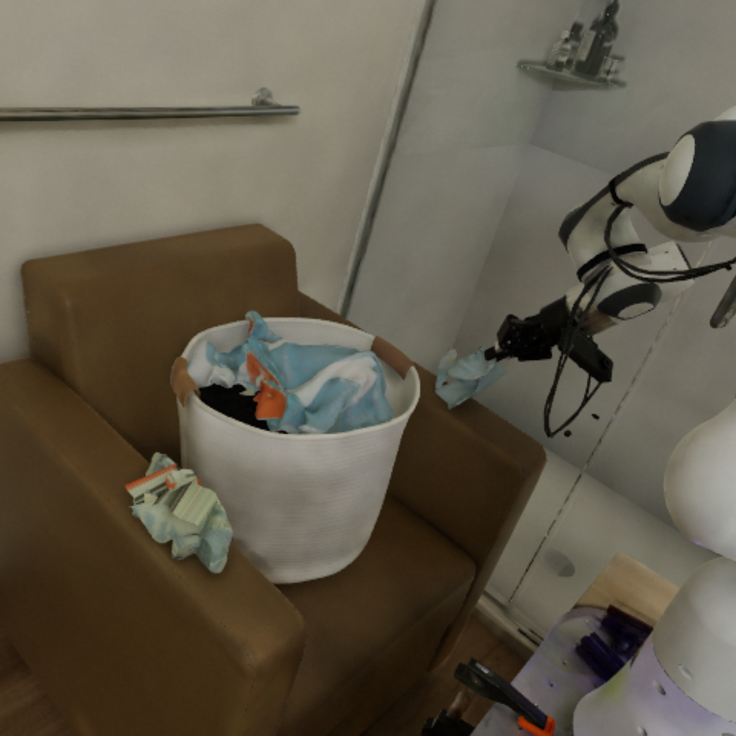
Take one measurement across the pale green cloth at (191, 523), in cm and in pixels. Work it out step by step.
Actual size ~ 15.8 cm
Endpoints: (145, 477), (226, 558)
Size in pixels = sqrt((226 - 145)**2 + (558 - 477)**2) = 115 px
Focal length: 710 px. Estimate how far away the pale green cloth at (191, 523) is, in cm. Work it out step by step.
Depth = focal length * actual size / size in pixels = 710 * 15.8 / 115 = 97.5 cm
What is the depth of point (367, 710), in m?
1.357
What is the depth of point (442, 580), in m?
1.326
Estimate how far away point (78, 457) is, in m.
1.049
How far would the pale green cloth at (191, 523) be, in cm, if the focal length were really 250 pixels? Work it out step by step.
Depth = focal length * actual size / size in pixels = 250 * 15.8 / 115 = 34.3 cm
